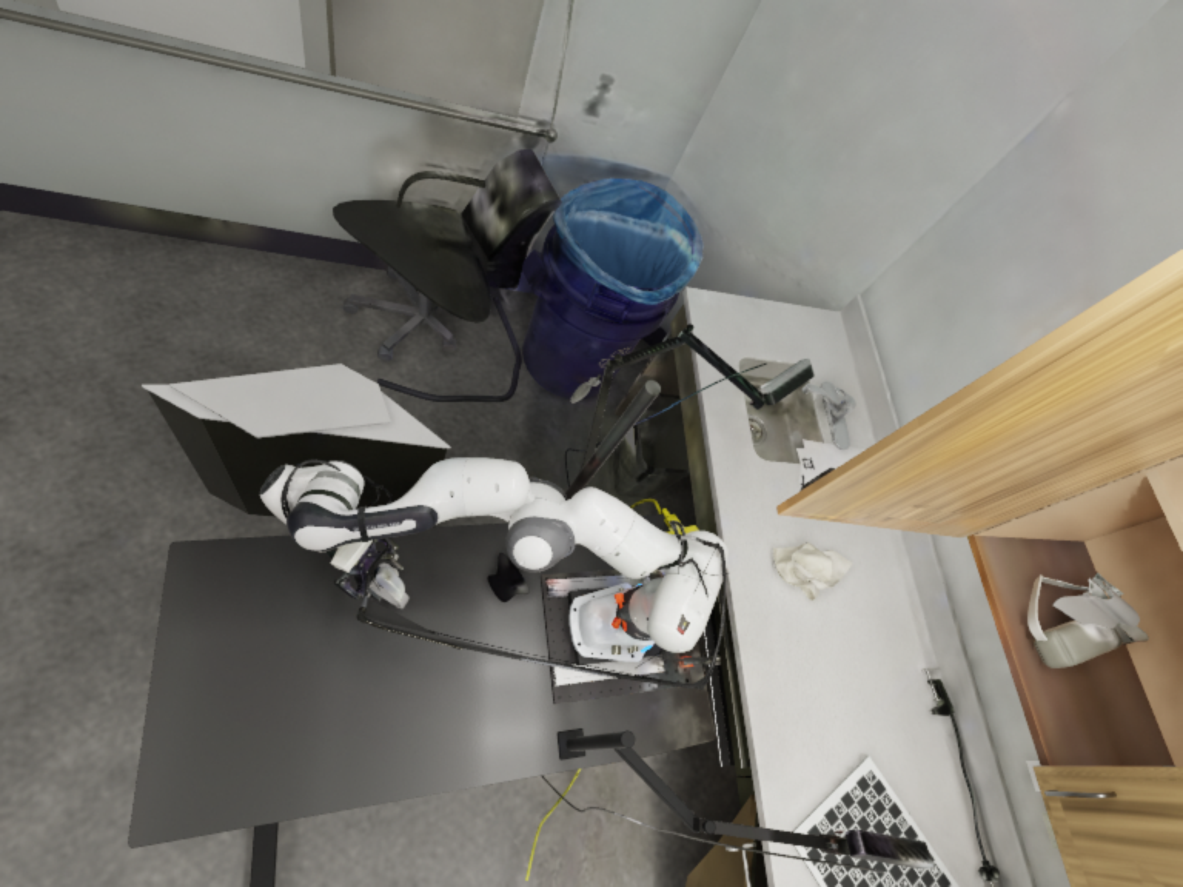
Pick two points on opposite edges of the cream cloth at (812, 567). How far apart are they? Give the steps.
Physical size ~ 17.4 cm
Opposite edges: (785, 547), (836, 585)
Apparent size = sqrt((836 - 785)**2 + (585 - 547)**2) = 64 px
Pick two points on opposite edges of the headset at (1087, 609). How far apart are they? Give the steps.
Physical size ~ 18.5 cm
Opposite edges: (1029, 629), (1121, 598)
Apparent size = sqrt((1121 - 1029)**2 + (629 - 598)**2) = 97 px
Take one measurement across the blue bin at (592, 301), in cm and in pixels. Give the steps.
Physical size ~ 94.4 cm
Opposite edges: (532, 378), (660, 187)
Apparent size = sqrt((660 - 532)**2 + (378 - 187)**2) = 230 px
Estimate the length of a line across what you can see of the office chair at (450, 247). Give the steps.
Physical size ~ 55.9 cm
Opposite edges: (434, 171), (467, 321)
Apparent size = sqrt((467 - 434)**2 + (321 - 171)**2) = 154 px
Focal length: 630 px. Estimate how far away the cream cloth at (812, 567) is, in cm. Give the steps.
Depth = focal length * physical size / apparent size = 630 * 17.4 / 64 = 171.3 cm
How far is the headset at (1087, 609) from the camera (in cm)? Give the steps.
Depth = focal length * physical size / apparent size = 630 * 18.5 / 97 = 120.2 cm
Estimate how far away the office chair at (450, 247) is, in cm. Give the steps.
Depth = focal length * physical size / apparent size = 630 * 55.9 / 154 = 228.7 cm
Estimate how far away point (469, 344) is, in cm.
281.9
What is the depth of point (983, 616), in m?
1.684
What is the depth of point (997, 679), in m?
1.631
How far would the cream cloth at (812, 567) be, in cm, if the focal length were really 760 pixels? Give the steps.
Depth = focal length * physical size / apparent size = 760 * 17.4 / 64 = 206.6 cm
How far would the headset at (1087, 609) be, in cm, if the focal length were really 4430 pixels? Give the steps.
Depth = focal length * physical size / apparent size = 4430 * 18.5 / 97 = 844.9 cm
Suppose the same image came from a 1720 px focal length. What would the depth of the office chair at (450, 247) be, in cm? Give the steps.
Depth = focal length * physical size / apparent size = 1720 * 55.9 / 154 = 624.3 cm
